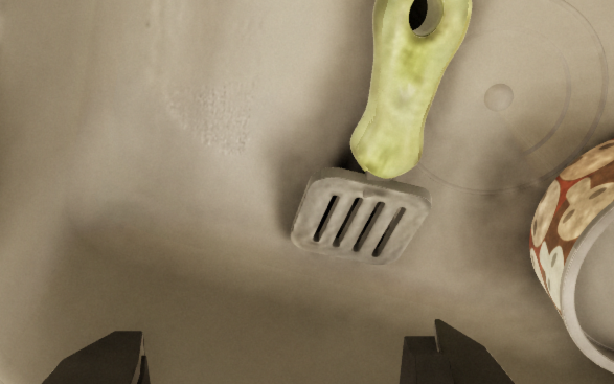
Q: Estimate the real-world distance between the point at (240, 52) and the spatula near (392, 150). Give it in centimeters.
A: approx. 5.0 cm
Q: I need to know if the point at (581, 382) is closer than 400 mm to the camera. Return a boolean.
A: true
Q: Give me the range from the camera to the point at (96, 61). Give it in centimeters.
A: approx. 17.5 cm
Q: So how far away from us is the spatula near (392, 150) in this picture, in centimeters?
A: approx. 17.7 cm
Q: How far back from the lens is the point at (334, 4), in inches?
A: approx. 7.1 in
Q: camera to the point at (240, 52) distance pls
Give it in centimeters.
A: approx. 18.7 cm
